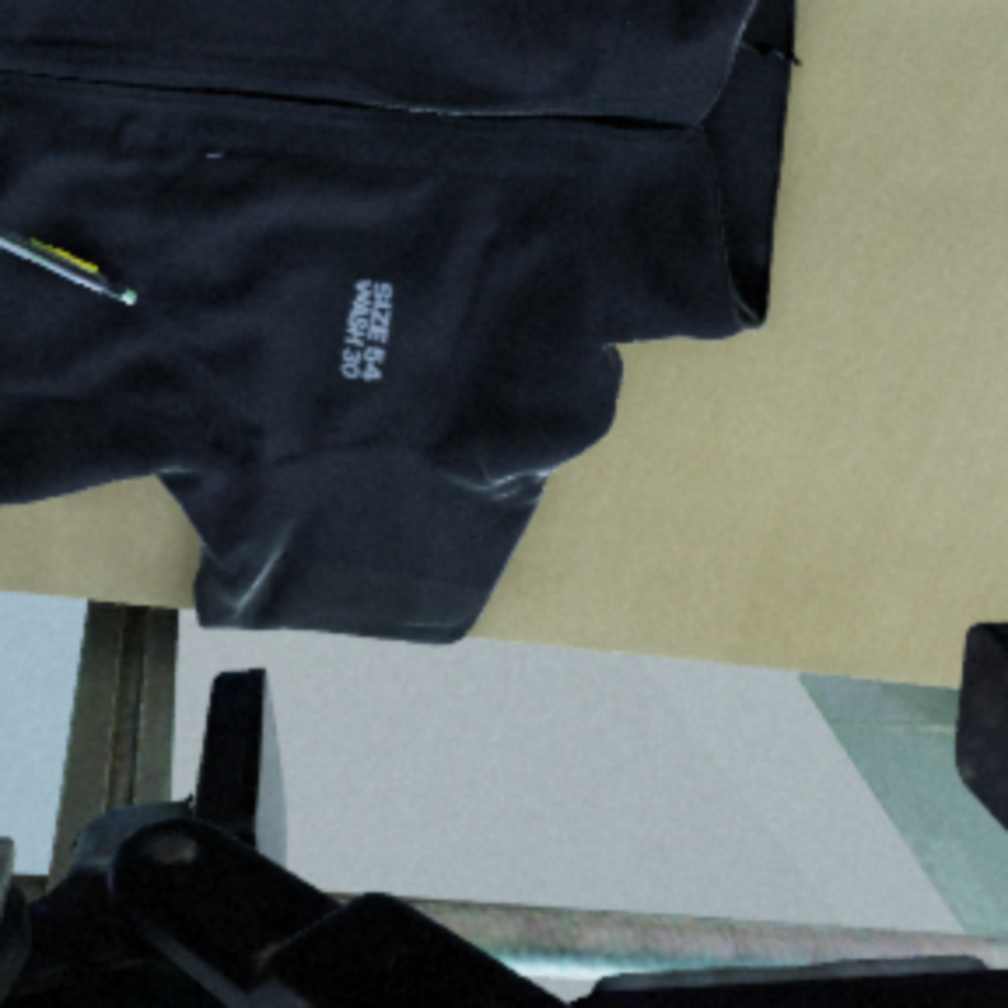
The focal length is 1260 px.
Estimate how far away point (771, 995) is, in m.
0.09
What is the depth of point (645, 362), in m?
0.71
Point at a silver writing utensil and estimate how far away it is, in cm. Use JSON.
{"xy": [33, 253], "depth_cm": 62.1}
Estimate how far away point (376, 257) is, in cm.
63.8
